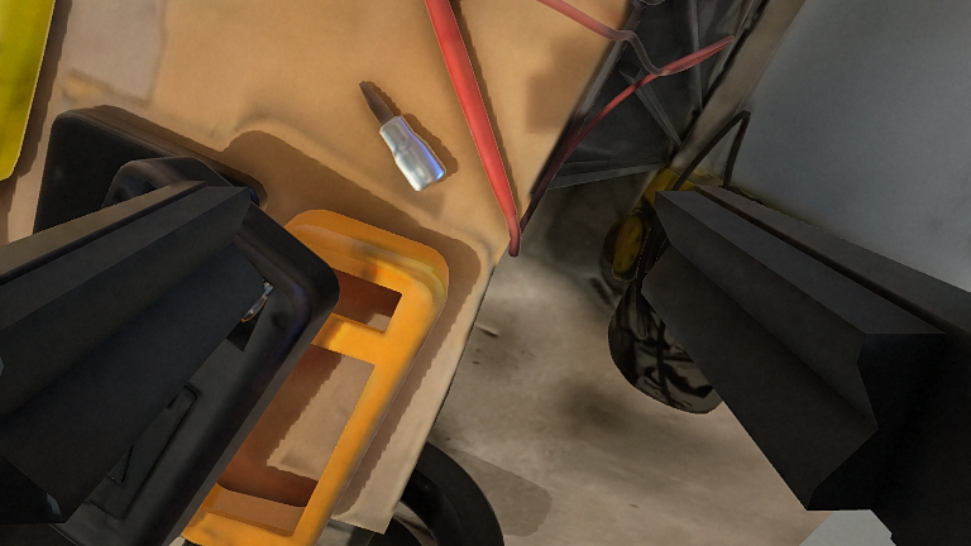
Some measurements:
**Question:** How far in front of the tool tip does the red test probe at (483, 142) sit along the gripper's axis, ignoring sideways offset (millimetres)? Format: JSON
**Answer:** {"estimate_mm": 119}

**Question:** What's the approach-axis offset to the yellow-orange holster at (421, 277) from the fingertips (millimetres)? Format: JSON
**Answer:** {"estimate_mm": 97}

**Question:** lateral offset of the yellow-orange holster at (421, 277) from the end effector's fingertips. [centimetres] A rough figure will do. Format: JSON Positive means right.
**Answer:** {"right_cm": -2}

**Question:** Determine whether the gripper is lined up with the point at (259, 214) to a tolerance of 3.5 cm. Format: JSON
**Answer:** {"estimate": false}

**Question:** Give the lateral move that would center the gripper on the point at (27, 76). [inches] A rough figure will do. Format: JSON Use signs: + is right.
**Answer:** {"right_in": -7}

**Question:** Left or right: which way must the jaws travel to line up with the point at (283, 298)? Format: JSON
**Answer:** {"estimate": "left"}

